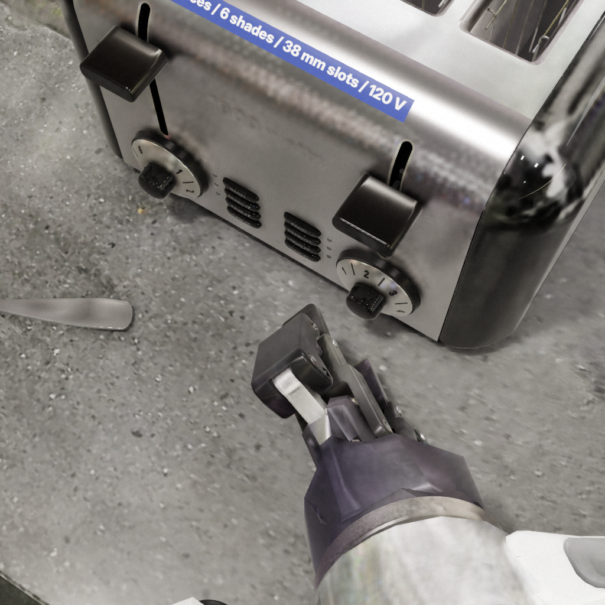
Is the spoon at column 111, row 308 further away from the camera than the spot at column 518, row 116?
yes
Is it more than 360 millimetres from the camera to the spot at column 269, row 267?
yes
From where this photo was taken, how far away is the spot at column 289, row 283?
Roughly 574 millimetres from the viewpoint.
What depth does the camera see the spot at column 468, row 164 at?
About 401 millimetres.
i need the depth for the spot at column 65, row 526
Roughly 516 millimetres.
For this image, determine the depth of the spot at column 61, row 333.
The depth is 561 millimetres.
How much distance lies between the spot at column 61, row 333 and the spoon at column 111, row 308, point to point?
roughly 33 millimetres
